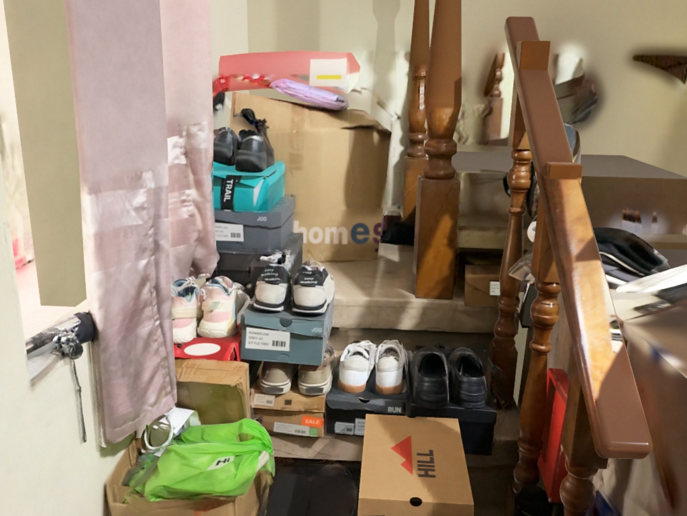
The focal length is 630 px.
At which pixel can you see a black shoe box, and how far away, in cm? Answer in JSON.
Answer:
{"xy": [462, 412], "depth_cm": 142.1}

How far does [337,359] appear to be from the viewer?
170.8 cm

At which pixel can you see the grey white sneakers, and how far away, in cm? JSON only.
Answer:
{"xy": [270, 284], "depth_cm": 143.4}

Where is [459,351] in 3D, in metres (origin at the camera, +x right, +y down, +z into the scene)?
(0.300, 0.243, 1.624)

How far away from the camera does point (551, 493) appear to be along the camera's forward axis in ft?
4.304

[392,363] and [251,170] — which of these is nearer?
[392,363]

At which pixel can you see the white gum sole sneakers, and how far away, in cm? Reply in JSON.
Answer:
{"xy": [363, 360], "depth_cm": 152.7}

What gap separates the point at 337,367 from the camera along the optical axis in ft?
5.440

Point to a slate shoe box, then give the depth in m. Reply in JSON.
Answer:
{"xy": [231, 240], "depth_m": 1.761}

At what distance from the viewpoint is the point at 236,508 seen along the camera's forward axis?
4.027ft

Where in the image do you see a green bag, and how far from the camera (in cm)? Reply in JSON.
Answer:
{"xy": [235, 461], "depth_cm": 121.8}

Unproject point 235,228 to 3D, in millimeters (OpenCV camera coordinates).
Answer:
(-303, -83, 1751)

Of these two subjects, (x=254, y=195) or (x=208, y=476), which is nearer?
(x=208, y=476)

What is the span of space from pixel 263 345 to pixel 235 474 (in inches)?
12.96

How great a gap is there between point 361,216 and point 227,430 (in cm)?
98.0

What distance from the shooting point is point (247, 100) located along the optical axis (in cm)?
188.2

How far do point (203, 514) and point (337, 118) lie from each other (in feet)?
4.097

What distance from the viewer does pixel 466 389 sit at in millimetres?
1422

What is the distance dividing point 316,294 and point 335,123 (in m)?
0.766

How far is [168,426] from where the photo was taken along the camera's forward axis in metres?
1.348

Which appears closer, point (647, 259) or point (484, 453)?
point (647, 259)

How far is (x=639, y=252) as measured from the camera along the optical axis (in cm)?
131.1
